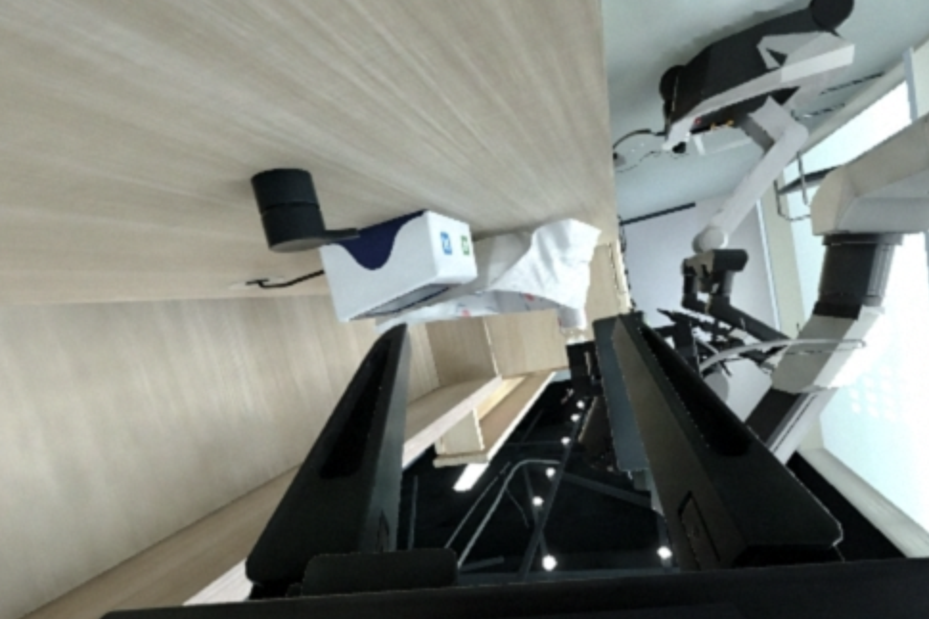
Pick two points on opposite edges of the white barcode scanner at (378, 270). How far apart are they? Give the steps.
Actual size: about 13.4 cm
Opposite edges: (329, 286), (470, 242)
Size in the image = sqrt((470 - 329)^2 + (286 - 242)^2) = 148 px
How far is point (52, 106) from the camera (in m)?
0.14
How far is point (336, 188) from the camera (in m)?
0.27
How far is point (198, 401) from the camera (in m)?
0.51
